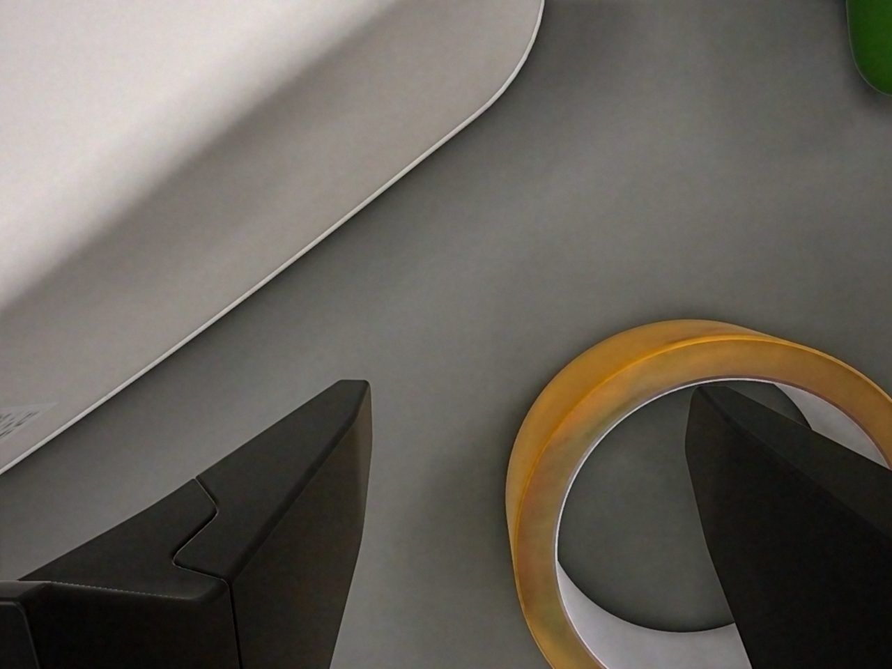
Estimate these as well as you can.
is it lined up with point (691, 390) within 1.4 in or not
no

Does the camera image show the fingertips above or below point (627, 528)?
above

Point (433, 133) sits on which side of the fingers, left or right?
left

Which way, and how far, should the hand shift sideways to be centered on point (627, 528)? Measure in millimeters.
36 mm to the right

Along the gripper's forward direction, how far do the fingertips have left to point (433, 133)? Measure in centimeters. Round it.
10 cm

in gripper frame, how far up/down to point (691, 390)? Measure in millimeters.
47 mm down

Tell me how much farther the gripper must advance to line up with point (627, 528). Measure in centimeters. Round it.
8 cm

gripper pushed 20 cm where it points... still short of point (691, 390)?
no

